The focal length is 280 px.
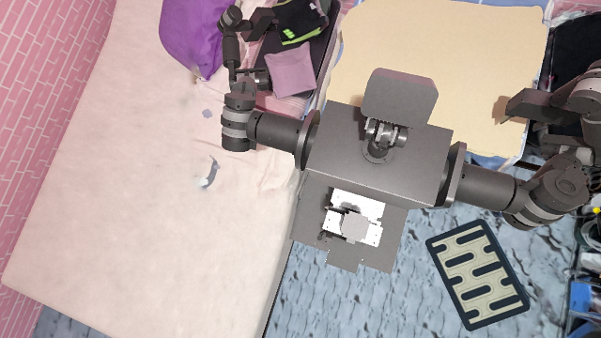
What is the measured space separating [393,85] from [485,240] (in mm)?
1574

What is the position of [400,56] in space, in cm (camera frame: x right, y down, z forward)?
(38.2, -42.9, 105.9)

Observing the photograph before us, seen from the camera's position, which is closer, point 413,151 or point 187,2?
point 413,151

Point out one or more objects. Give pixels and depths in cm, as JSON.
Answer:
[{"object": "dark rectangular slab", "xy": [271, 44], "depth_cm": 133.1}, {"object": "patterned floor rug", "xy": [476, 273], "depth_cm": 156.7}, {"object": "blue box", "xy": [581, 292], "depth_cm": 138.2}]

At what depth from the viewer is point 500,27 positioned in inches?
40.22

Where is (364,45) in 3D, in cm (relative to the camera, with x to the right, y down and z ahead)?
(25.3, -48.5, 108.8)

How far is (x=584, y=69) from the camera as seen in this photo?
1053mm

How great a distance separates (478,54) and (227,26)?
0.935m

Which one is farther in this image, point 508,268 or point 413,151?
point 508,268

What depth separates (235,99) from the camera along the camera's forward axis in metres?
0.714

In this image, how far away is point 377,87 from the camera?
43.7 cm

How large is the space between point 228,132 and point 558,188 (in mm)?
756

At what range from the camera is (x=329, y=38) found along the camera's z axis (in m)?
1.297

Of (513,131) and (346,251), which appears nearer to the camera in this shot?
(346,251)

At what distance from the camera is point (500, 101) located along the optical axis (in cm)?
97.5

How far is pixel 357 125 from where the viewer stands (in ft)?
2.068

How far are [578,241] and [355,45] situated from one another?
5.172ft

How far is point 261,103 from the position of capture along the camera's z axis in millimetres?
1299
